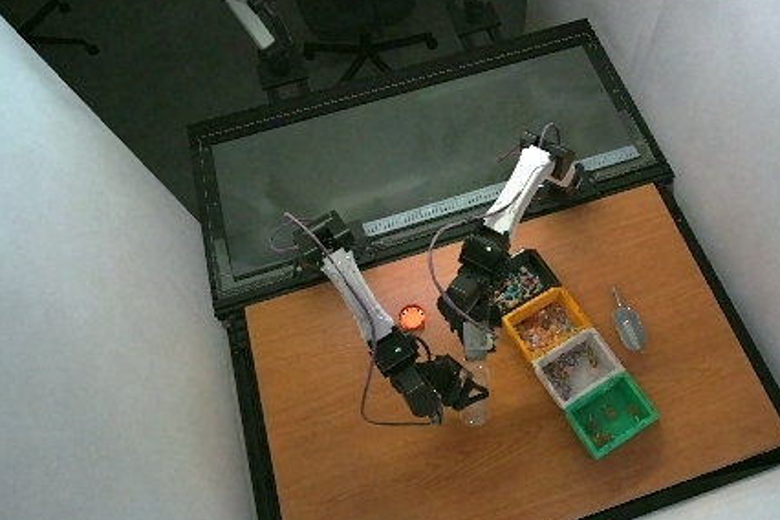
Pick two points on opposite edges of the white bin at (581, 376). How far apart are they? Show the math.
True span: about 12.0 cm
Edges: (561, 342), (591, 389)
Span in pixels = sqrt((591 - 561)^2 + (389 - 342)^2) = 56 px
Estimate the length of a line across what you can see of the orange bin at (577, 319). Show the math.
True span: about 12.0 cm
Edges: (533, 299), (559, 344)
Span in pixels = sqrt((559 - 533)^2 + (344 - 299)^2) = 52 px
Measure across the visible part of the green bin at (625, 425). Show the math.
True span: about 12.3 cm
Edges: (593, 388), (627, 439)
Span in pixels = sqrt((627 - 593)^2 + (439 - 388)^2) = 61 px
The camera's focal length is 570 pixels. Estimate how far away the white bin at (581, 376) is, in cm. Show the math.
Depth = focal length * true span / span in pixels = 570 * 12.0 / 56 = 122.1 cm
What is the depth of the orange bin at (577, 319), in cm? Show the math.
Depth = focal length * true span / span in pixels = 570 * 12.0 / 52 = 131.5 cm
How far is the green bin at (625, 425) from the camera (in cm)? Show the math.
Depth = focal length * true span / span in pixels = 570 * 12.3 / 61 = 114.9 cm
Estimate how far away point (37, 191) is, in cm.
84.4
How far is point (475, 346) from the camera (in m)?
1.051
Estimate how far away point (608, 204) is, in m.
1.495
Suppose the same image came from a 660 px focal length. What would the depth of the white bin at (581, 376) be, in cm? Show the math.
Depth = focal length * true span / span in pixels = 660 * 12.0 / 56 = 141.4 cm
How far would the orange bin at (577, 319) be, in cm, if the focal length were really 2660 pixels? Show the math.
Depth = focal length * true span / span in pixels = 2660 * 12.0 / 52 = 613.8 cm
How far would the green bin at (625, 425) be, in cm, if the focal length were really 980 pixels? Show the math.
Depth = focal length * true span / span in pixels = 980 * 12.3 / 61 = 197.6 cm
